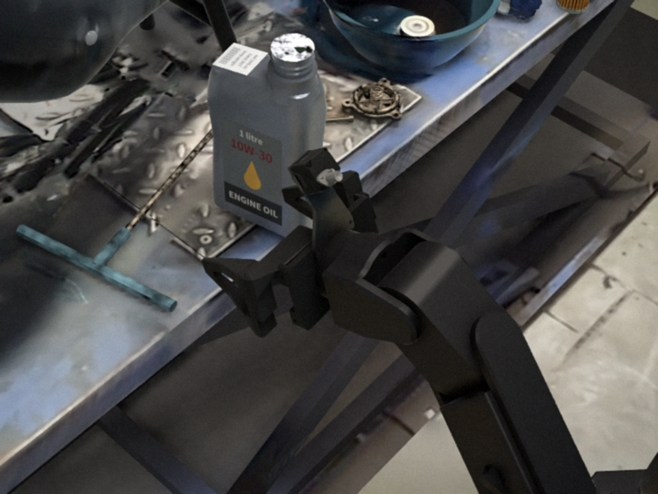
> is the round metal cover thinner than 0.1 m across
yes
